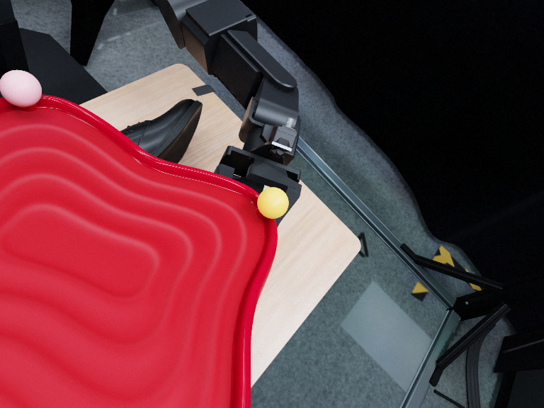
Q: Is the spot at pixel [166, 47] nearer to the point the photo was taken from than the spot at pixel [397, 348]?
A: nope
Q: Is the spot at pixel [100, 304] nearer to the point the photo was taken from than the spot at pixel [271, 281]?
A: yep
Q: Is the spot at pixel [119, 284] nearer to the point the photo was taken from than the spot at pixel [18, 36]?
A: yep
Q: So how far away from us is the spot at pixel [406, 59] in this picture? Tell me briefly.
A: Close to 64.3 inches.
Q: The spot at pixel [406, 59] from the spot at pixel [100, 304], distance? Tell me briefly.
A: About 67.6 inches, straight-line.
